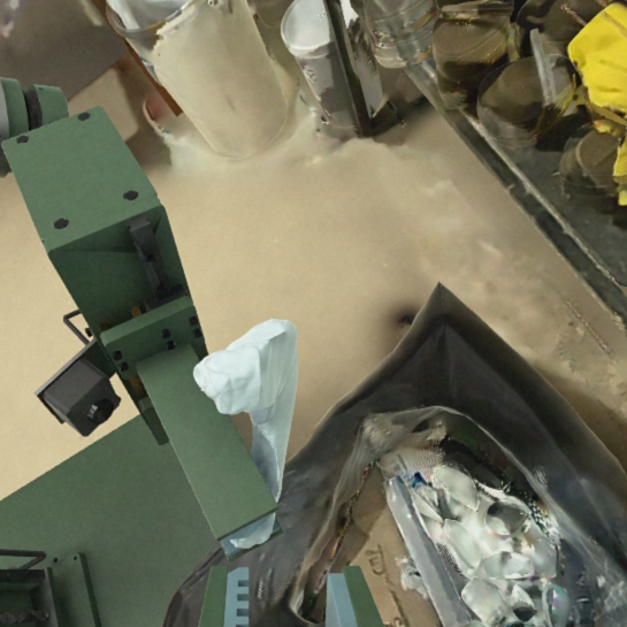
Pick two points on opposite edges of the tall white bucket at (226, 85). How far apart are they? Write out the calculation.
Real span ≈ 25.5 cm
Edges: (146, 67), (256, 25)
Span in the image = √((256 − 146)² + (67 − 25)²) = 118 px
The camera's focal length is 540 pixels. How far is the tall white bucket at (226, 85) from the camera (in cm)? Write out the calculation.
Distance = focal length × real span / span in the image = 540 × 25.5 / 118 = 116.7 cm
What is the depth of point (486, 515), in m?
0.595
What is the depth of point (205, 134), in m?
1.347
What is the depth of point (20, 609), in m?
0.828
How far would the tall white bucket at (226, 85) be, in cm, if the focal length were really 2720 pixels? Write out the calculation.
Distance = focal length × real span / span in the image = 2720 × 25.5 / 118 = 587.8 cm
